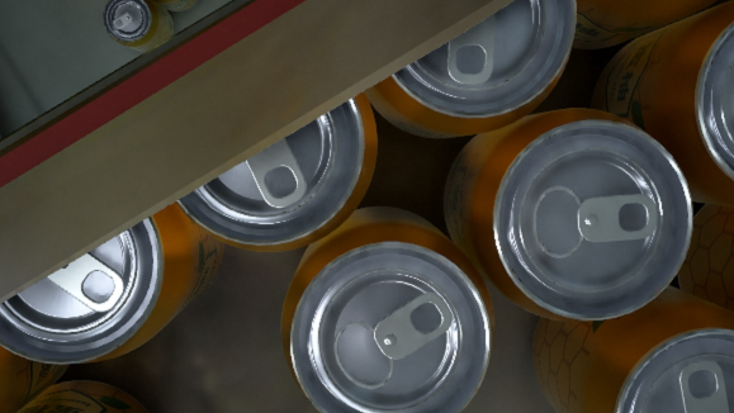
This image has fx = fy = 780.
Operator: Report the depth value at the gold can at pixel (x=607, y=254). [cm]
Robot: Around 22.5 cm.
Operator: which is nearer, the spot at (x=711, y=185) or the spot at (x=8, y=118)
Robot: The spot at (x=711, y=185).
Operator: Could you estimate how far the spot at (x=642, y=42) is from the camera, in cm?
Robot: Around 27.6 cm.
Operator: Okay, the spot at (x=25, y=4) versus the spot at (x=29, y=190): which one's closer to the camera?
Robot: The spot at (x=29, y=190).
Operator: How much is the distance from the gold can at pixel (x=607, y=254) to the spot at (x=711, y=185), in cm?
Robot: Around 3.9 cm.
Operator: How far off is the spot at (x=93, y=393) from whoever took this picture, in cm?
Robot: Around 29.3 cm.
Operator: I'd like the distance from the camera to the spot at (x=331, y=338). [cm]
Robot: Around 22.5 cm.
